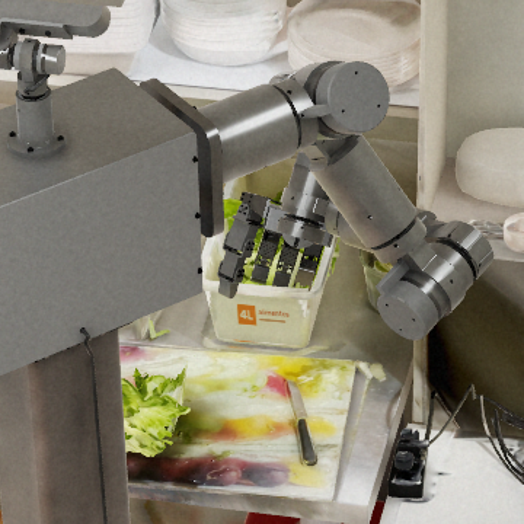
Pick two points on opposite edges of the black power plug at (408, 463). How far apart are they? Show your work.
Actual span ≈ 5.1 cm
Opposite edges: (391, 461), (427, 466)
Span in pixels = √((427 - 391)² + (466 - 461)²) = 36 px
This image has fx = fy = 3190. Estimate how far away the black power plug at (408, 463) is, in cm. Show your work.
Depth = focal length · actual span / span in pixels = 3190 · 5.1 / 36 = 451.9 cm
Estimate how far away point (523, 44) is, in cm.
428.6
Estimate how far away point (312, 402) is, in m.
4.403
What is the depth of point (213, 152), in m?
3.640
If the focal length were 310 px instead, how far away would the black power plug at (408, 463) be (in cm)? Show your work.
Depth = focal length · actual span / span in pixels = 310 · 5.1 / 36 = 43.9 cm
